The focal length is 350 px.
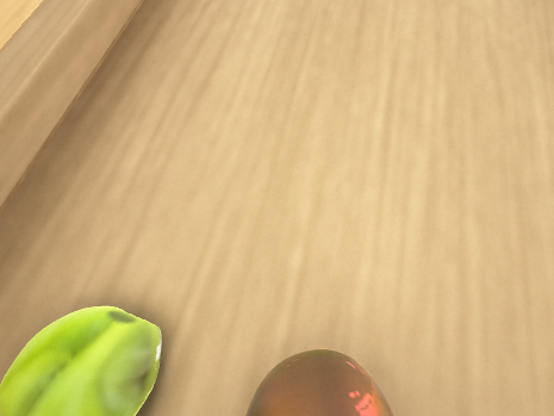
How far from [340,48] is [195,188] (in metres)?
0.13

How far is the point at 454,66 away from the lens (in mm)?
211

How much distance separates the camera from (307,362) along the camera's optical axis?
0.08 meters

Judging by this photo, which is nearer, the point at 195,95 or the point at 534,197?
the point at 534,197

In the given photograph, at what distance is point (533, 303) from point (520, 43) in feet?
0.56

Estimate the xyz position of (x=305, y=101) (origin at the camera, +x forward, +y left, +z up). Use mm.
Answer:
(203, -17, 60)

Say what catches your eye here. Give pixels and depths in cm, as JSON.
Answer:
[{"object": "lime green pepper", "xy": [107, 379], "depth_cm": 11.6}]

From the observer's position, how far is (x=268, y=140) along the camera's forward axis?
191 mm

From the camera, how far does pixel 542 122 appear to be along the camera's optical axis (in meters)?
0.19

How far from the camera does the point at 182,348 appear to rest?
141 mm

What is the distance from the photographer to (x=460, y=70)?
0.686 feet

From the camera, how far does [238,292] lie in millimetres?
151

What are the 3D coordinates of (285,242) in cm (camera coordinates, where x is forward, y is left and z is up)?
(16.1, -0.4, -1.6)

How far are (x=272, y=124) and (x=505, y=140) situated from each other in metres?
0.12

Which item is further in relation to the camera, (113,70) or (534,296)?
(113,70)

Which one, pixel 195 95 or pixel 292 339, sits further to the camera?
pixel 195 95

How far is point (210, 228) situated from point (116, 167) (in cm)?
6.2

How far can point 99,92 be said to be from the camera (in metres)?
0.22
